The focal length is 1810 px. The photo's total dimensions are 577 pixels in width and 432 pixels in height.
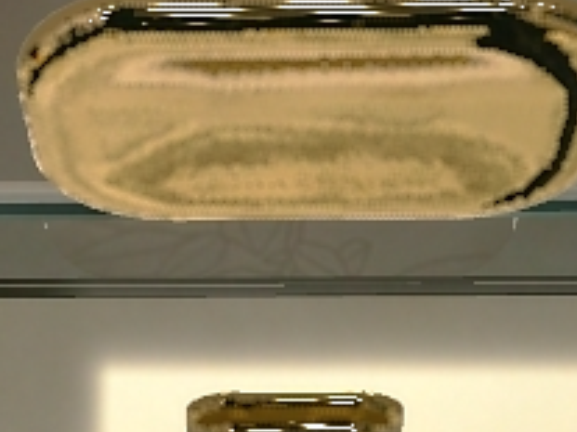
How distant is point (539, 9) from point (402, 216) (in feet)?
0.09

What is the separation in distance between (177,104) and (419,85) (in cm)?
1.6

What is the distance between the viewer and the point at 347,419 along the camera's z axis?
0.19 m

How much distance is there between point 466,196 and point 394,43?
22 millimetres

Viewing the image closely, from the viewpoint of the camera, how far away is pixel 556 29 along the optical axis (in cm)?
10.9

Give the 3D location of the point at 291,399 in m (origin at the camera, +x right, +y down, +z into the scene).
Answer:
(0.000, 0.019, 0.188)

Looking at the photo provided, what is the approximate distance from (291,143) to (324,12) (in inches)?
0.70

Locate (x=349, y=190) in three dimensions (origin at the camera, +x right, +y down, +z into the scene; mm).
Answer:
(4, -2, 128)

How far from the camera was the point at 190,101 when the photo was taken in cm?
11.9

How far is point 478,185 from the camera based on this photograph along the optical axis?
12.8 cm

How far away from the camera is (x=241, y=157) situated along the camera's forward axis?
125mm

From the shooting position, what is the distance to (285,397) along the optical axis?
188 millimetres

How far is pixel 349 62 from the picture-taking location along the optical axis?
0.371 feet

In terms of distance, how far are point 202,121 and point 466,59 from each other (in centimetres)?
1.9

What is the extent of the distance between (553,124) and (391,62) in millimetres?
13

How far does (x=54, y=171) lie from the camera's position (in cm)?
12.4

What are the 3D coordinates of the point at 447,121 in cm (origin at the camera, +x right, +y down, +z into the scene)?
(1.1, -0.6, 12.2)

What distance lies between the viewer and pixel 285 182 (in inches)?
5.02
